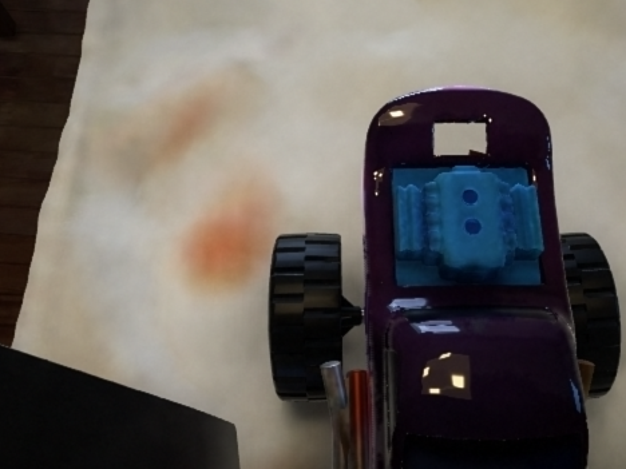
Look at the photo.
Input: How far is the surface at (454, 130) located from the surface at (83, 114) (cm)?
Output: Roughly 7.9 cm.
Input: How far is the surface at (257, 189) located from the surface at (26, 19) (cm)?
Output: Roughly 142.8 cm.
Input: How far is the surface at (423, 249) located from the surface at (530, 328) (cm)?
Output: Roughly 1.6 cm.
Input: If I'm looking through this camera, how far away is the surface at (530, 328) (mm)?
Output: Maybe 63 mm.
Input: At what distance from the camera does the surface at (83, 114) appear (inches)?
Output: The camera is 5.3 in from the surface at (83, 114).
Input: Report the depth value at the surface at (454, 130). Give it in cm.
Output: Roughly 12.9 cm from the viewpoint.
